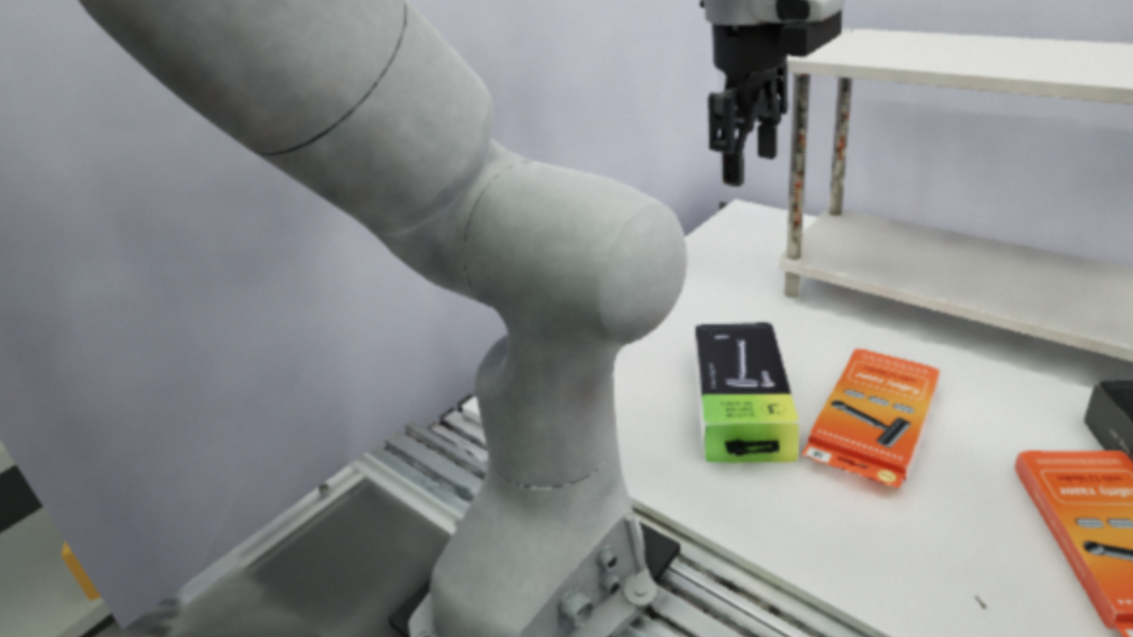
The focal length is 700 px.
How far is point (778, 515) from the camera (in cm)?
68.3
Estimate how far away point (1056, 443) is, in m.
0.74
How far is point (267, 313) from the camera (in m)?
0.67
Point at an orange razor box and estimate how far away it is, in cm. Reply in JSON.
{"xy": [889, 389], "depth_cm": 79.6}
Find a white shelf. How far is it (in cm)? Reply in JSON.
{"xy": [848, 239], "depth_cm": 103.5}
